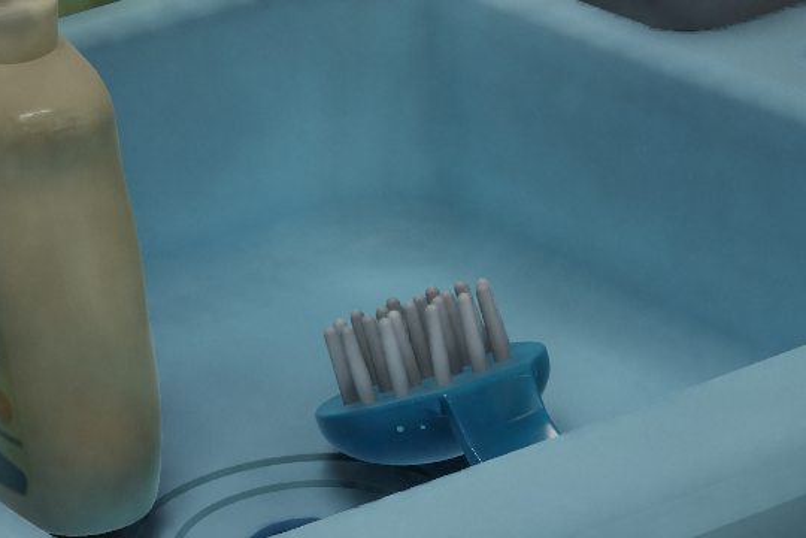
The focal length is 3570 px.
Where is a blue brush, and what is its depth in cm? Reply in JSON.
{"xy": [412, 408], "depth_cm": 57.9}
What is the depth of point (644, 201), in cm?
62.3
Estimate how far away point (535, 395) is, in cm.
58.2
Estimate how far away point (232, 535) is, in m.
0.590
